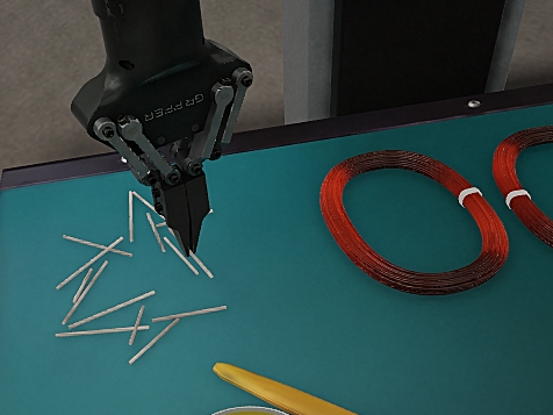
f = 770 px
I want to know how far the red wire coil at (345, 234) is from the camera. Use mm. ~503 mm
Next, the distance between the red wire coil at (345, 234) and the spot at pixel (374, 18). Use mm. ~269 mm
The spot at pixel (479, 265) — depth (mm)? ~470 mm
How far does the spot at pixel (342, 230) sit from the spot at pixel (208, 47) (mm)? ~173 mm
